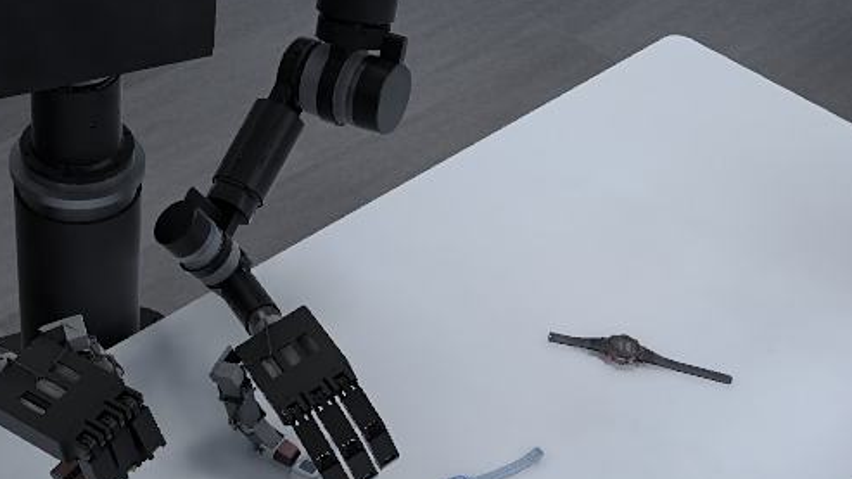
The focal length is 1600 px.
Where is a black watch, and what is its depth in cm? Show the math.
Pixel: (635, 351)
Endpoints: (584, 337), (730, 383)
Span in the image = sqrt((730 - 584)^2 + (383 - 337)^2) = 153 px
True span ≈ 20.4 cm
Distance from the camera = focal length * true span / span in the image = 1600 * 20.4 / 153 = 213.3 cm
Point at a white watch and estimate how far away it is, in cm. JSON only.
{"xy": [305, 466], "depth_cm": 201.7}
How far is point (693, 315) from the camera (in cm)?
227.1
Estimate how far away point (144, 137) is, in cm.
380.7
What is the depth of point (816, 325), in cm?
226.6
